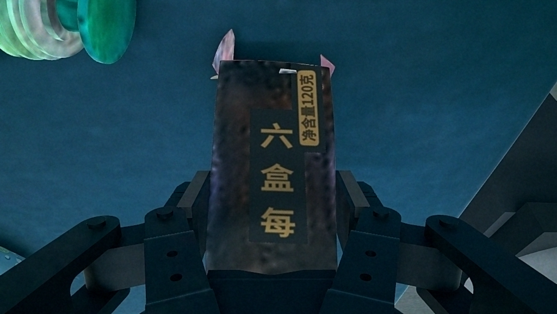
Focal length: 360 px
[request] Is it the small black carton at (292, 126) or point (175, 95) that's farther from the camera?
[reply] Point (175, 95)
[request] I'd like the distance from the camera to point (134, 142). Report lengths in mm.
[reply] 224 mm
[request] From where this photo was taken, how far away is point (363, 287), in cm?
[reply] 7.1 cm
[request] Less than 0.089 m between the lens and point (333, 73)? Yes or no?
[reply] No
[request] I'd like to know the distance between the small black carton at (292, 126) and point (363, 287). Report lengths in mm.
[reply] 87 mm
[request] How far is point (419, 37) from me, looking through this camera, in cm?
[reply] 17.7 cm
